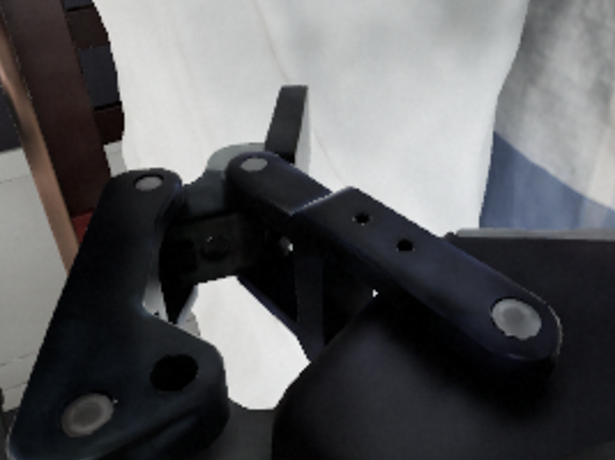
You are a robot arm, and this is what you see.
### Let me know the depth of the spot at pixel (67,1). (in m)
~1.727 m

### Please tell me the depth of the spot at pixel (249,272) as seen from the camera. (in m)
~0.122 m

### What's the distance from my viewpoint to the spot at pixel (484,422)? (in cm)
~7.2 cm

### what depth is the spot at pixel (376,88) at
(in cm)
~21.0 cm

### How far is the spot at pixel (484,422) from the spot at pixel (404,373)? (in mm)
~11 mm

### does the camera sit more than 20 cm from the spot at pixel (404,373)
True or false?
false

